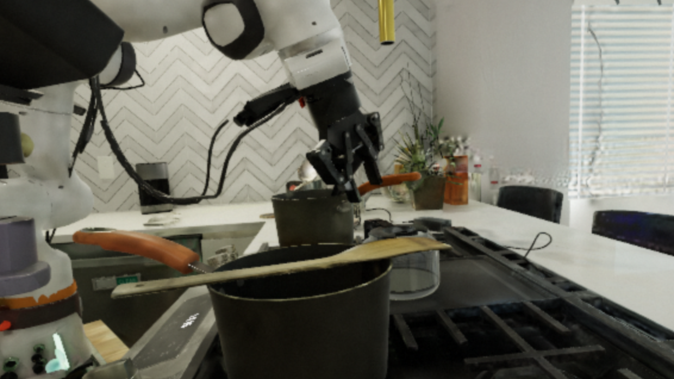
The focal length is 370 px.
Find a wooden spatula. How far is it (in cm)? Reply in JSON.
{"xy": [419, 244], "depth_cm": 38.2}
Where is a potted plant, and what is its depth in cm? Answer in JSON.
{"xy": [420, 193], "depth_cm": 151.8}
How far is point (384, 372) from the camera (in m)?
0.336
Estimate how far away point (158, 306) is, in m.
1.498
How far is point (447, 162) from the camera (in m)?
1.656
